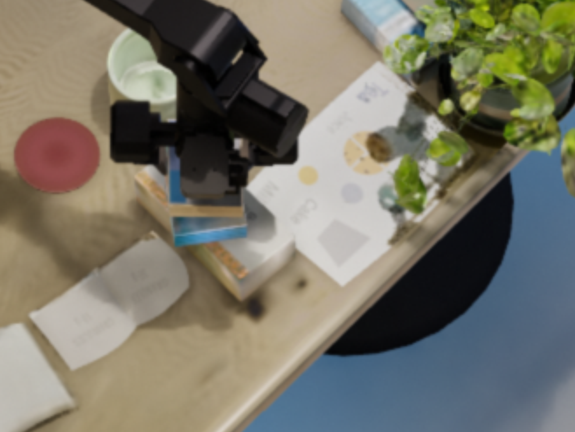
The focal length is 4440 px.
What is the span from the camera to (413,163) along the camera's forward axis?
452.2cm

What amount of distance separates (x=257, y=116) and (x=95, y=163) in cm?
37.2

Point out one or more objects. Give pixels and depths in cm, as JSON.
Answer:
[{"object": "white folded napkin", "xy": [14, 382], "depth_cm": 449.0}, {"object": "green plant", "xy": [514, 4], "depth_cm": 461.2}]

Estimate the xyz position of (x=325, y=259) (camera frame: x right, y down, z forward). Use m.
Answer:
(0.040, 0.045, 4.571)

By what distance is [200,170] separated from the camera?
14.314 feet

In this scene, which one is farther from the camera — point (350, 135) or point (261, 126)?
point (350, 135)

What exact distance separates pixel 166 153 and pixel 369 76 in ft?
0.869

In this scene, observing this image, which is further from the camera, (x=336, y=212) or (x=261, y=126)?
(x=336, y=212)

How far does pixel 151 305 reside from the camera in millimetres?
4539

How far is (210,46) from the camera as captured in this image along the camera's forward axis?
4.245 meters

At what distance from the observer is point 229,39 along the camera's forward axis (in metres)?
4.257

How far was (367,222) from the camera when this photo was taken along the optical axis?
459.2 cm

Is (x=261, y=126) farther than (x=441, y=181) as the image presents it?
No

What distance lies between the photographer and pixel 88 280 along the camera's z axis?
4.547 metres

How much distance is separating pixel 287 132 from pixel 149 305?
32.6 cm

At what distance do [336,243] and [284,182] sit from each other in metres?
0.090

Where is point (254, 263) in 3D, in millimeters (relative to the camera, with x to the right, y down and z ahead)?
(-34, 48, 4511)

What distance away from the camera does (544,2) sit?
4486 mm
